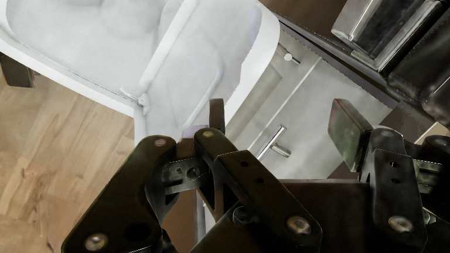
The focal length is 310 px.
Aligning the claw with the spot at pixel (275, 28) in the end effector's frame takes 0.022m to the right and 0.020m up.
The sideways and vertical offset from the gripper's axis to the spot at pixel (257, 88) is 0.040m to the right and 0.128m down.
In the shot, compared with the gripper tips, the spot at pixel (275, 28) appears higher.
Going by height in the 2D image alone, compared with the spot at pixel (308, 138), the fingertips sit higher.
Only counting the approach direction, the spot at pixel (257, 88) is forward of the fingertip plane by 0.366m.
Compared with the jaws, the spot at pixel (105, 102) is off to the left.
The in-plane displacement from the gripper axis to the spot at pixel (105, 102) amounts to 0.230m to the left and 0.144m down.
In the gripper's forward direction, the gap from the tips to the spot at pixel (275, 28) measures 0.134m.
